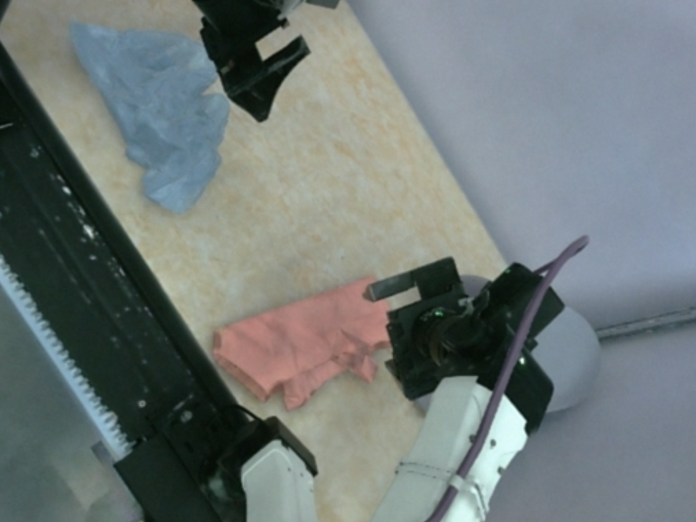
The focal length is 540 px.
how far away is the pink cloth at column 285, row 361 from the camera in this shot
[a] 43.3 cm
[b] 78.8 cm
b
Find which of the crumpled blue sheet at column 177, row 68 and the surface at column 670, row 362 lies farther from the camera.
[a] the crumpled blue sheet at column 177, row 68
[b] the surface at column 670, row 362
b
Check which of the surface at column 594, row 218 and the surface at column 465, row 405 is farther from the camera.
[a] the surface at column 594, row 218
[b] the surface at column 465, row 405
a
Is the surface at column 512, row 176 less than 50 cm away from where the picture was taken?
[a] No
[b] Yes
a
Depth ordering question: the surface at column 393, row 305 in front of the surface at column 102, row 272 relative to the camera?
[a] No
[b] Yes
a
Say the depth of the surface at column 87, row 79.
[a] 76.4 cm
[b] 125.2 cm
a
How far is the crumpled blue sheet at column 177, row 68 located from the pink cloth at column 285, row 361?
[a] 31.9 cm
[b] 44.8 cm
b
